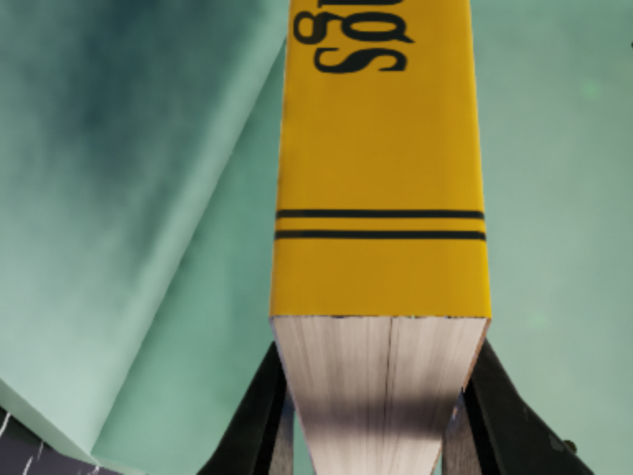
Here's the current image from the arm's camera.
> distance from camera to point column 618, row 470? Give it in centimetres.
Around 21.6 cm
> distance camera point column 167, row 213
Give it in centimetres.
Around 24.0 cm
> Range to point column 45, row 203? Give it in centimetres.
Around 17.6 cm
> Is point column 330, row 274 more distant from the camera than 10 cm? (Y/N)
N
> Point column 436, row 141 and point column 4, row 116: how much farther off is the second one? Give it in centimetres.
Around 6.5 cm
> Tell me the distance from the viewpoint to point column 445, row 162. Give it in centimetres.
Around 8.9 cm
